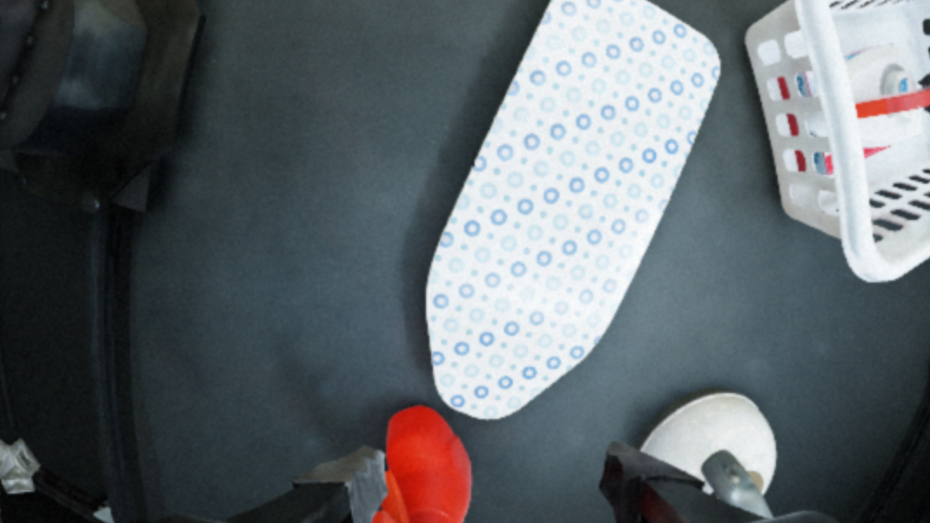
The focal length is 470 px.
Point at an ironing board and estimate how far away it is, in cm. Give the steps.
Location: (570, 113)
Endpoints: (472, 166), (647, 247)
Apparent span = sqrt((647 - 472)^2 + (247 - 166)^2) = 193 px
Real span ≈ 11.5 cm
Distance from the camera = focal length * real span / apparent span = 470 * 11.5 / 193 = 28.0 cm
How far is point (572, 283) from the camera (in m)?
0.277
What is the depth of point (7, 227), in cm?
26.6
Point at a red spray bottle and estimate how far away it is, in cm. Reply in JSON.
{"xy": [418, 470], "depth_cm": 26.3}
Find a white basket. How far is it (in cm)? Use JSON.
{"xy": [826, 28], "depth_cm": 18.5}
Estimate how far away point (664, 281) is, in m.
0.319
